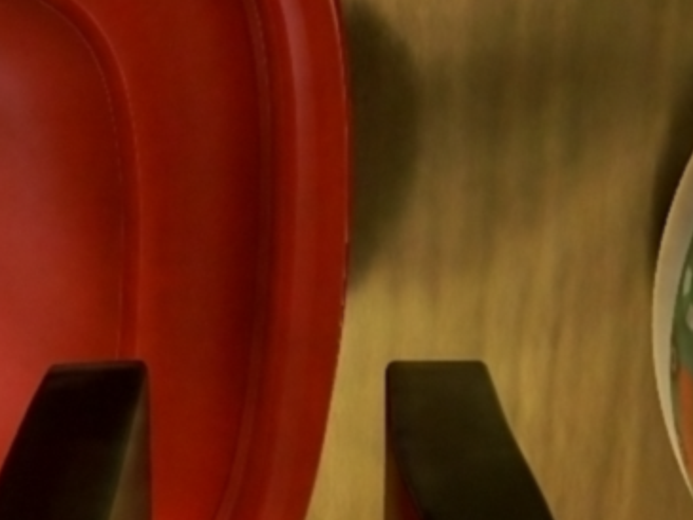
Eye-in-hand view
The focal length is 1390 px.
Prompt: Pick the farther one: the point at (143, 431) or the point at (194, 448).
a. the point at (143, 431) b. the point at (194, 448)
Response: b

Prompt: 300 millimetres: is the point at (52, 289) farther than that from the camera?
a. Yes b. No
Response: b

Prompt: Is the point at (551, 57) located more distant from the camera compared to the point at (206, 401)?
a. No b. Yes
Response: b

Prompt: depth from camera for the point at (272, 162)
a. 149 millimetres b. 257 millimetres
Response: a

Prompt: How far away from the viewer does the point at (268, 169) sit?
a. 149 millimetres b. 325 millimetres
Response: a

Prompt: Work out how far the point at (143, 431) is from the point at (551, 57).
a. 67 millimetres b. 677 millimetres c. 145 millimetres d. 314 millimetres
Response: c

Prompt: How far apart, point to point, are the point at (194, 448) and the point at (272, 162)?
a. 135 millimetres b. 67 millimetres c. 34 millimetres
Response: c

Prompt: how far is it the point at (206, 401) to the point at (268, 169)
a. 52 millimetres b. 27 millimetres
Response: b

